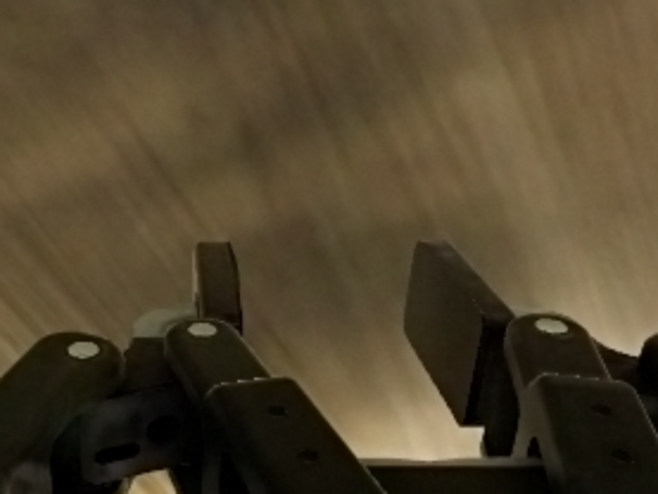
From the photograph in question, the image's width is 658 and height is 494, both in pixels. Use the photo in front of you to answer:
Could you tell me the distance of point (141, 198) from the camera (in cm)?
22.9

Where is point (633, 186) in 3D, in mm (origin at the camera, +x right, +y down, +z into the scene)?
(72, -14, 221)

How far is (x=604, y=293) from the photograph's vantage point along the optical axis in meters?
0.24

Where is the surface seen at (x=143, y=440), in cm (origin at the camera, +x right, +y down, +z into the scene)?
(-2.8, 2.9, 11.8)

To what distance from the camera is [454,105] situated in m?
0.21

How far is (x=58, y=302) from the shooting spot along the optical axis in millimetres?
252

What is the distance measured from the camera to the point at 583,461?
0.312 ft

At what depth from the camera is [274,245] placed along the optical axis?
0.774 feet

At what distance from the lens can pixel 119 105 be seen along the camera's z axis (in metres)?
0.21

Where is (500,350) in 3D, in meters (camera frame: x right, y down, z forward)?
(0.027, 0.017, 0.139)

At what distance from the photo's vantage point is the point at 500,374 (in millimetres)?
138

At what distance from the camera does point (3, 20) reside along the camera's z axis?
20.1 cm
